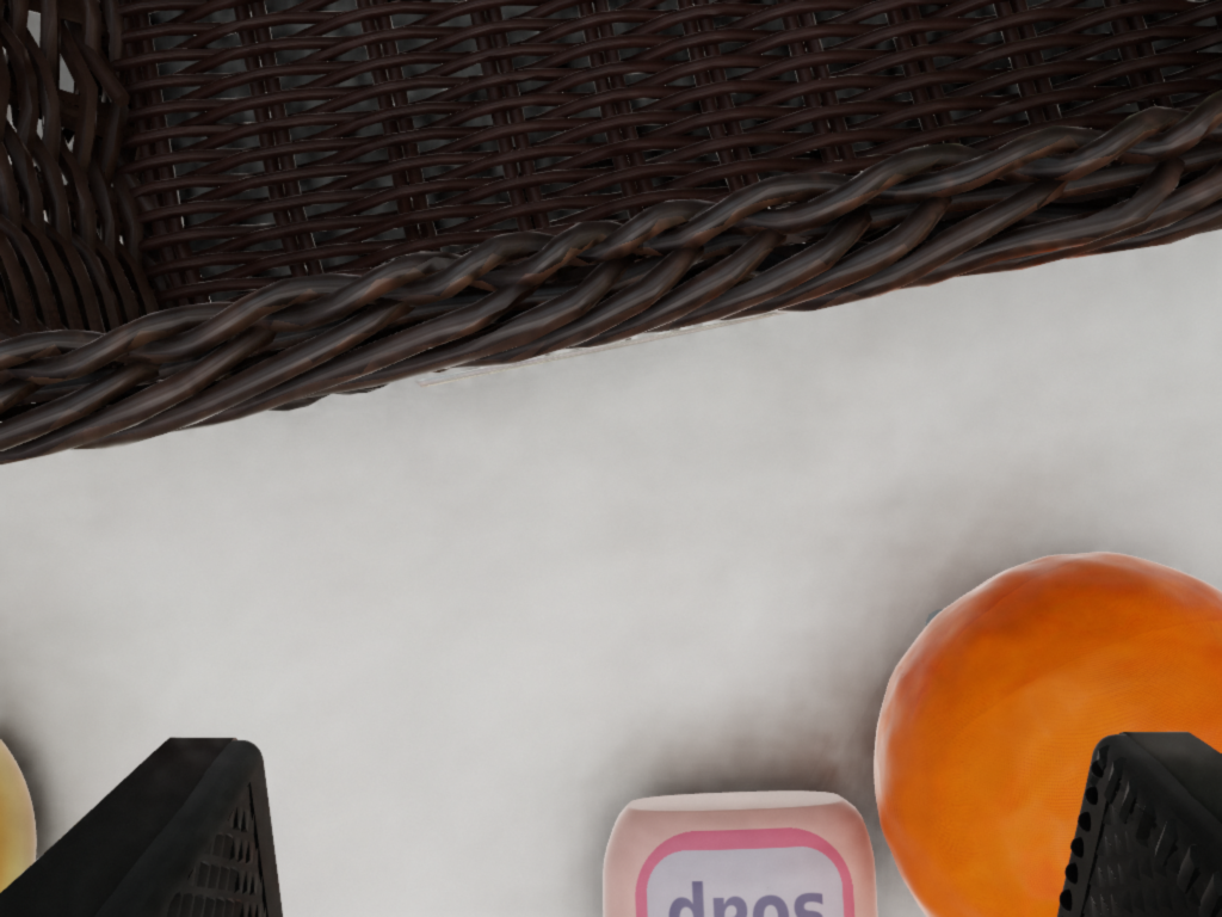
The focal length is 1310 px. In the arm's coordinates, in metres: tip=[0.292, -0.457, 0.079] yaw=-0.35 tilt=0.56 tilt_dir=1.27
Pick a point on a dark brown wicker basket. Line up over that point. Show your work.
Dark brown wicker basket: at (82, 311)
Spot straight below the gripper: (656, 701)
Gap right in the image ≈ -0.103 m
Gap up in the image ≈ 0.071 m
Image right, in the arm's axes = (cos(yaw), sin(yaw)) = (cos(-0.35), sin(-0.35)) = (0.939, -0.343)
Image up, in the arm's axes = (-sin(yaw), cos(yaw)) = (0.343, 0.939)
Move = gap right × image right + gap up × image up = -0.103 × (0.939, -0.343) + 0.071 × (0.343, 0.939) = (-0.072, 0.102) m
New position = tip + move = (0.292, -0.457) + (-0.072, 0.102) = (0.220, -0.355) m
Distance to move = √((-0.072)² + 0.102²) = 0.125 m
Lined up to begin with (within 0.02 m)? 0.125 ≥ 0.02, so no
